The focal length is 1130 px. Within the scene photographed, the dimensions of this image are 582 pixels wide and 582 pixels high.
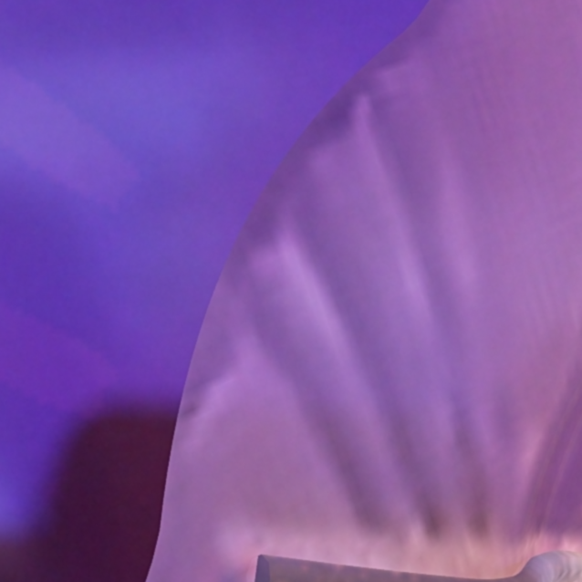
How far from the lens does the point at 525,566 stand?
10.4 cm

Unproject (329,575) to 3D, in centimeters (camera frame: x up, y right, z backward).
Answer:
(-2.1, 0.3, -8.6)

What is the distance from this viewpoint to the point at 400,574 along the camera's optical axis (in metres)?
0.09

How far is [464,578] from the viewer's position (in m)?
0.10

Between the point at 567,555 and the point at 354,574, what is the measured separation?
33mm

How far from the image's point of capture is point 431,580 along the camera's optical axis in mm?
92

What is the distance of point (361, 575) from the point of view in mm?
87

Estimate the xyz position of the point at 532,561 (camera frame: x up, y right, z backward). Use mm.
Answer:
(-25, 22, -106)

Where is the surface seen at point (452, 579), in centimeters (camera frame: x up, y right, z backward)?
(-2.4, 1.3, -9.4)

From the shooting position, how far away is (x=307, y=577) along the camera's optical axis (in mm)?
84

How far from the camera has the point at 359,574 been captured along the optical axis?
8.7 centimetres

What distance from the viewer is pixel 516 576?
0.10 metres

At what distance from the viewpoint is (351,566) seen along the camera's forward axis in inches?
3.48
